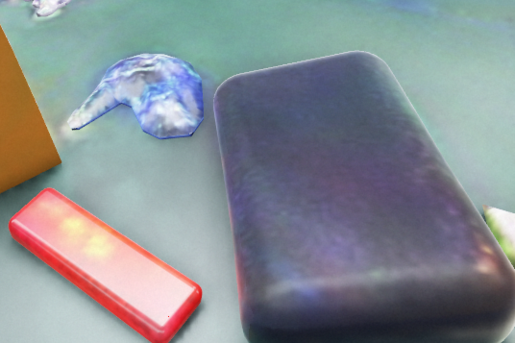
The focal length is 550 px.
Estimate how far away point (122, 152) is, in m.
0.247
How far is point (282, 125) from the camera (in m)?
0.208
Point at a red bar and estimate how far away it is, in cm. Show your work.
Location: (107, 268)
Endpoints: (82, 291), (124, 235)
Apparent span = √((124 - 82)² + (291 - 235)²) = 70 px
Actual span ≈ 2.5 cm
Depth = focal length × actual span / apparent span = 550 × 2.5 / 70 = 19.6 cm
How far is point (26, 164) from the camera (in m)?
0.234
